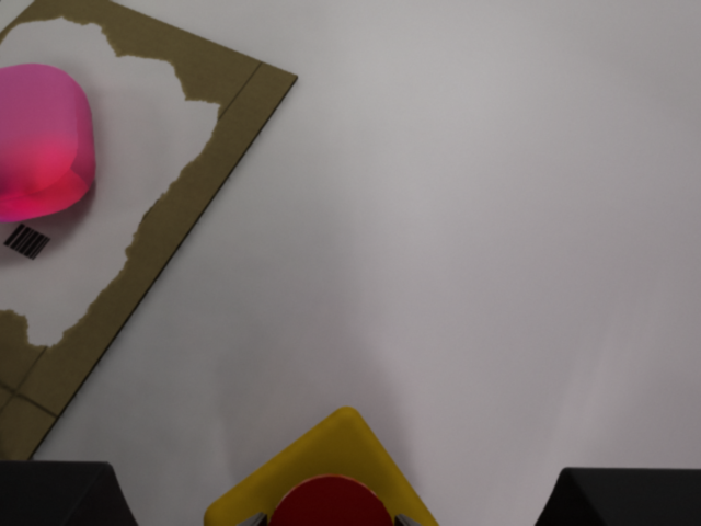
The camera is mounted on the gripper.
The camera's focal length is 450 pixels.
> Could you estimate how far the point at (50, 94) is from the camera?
About 0.258 m
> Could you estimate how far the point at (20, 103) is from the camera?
About 0.253 m
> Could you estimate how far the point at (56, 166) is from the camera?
About 0.243 m
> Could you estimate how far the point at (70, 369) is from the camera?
About 0.234 m
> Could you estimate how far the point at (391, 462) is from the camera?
About 0.171 m
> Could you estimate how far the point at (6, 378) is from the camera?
About 0.231 m
